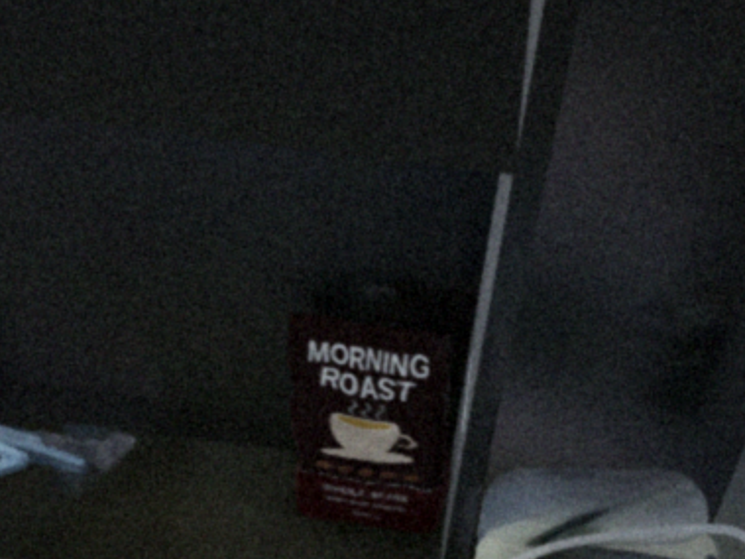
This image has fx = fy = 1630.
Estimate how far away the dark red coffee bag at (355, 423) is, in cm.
133.9
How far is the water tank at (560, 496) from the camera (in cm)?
129.1
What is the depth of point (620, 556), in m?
1.202
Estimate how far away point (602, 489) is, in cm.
124.4
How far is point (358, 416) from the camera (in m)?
1.318
